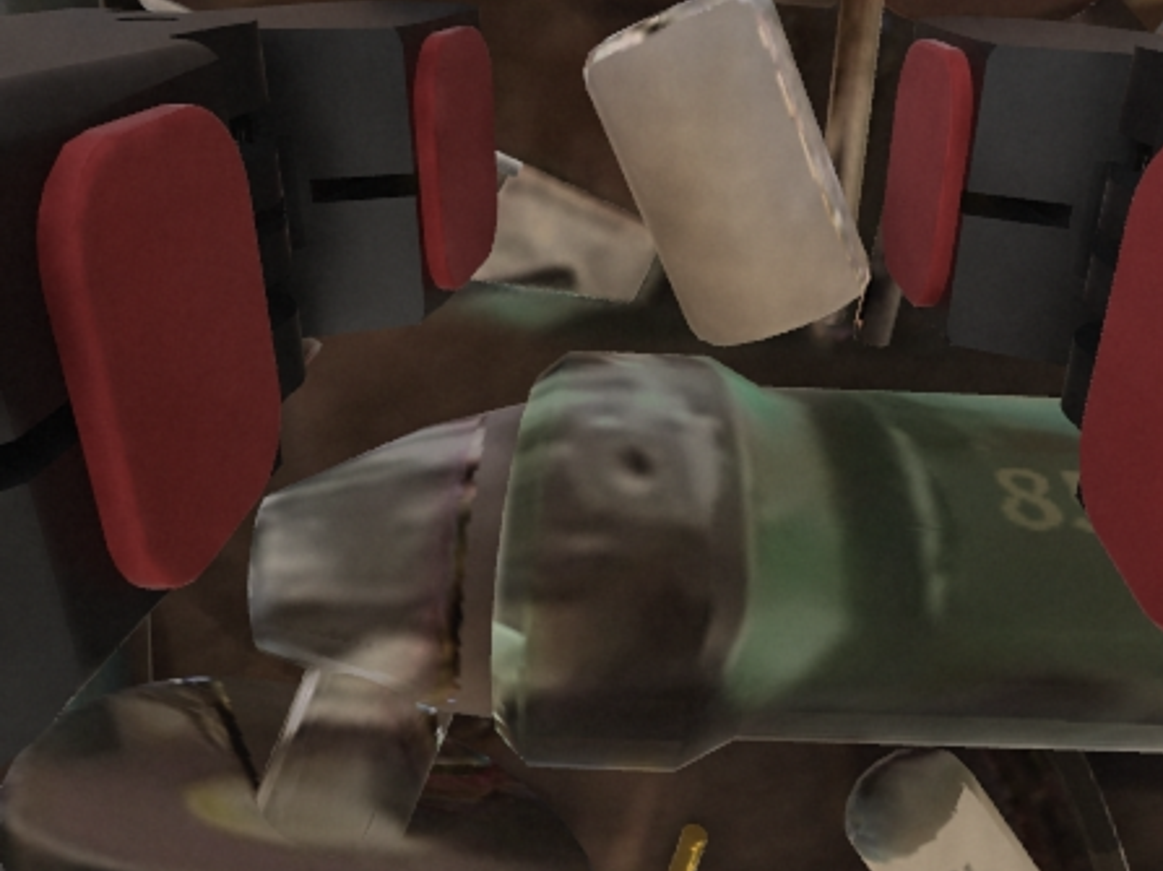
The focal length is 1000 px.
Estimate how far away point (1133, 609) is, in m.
0.138
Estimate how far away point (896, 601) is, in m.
0.136
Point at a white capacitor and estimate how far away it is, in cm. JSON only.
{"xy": [669, 118], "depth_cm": 14.8}
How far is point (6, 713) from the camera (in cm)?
6.4
